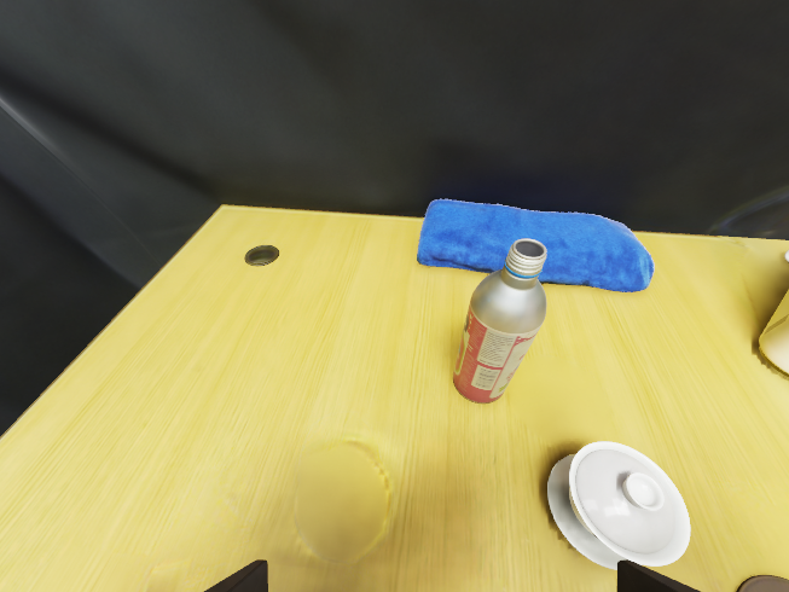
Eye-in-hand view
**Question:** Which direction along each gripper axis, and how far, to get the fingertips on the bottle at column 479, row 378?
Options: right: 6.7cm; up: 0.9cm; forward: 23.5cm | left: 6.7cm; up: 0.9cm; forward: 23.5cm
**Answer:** right: 6.7cm; up: 0.9cm; forward: 23.5cm

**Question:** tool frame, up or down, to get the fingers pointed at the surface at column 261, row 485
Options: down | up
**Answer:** down

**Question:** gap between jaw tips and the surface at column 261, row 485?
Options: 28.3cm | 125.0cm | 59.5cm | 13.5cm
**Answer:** 28.3cm

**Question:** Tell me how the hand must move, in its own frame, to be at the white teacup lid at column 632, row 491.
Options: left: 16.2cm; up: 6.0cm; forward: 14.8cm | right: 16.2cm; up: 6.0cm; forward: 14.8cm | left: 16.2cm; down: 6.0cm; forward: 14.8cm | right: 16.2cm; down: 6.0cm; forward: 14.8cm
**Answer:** right: 16.2cm; down: 6.0cm; forward: 14.8cm

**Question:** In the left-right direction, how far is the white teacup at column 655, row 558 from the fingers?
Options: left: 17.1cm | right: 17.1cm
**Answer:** right: 17.1cm

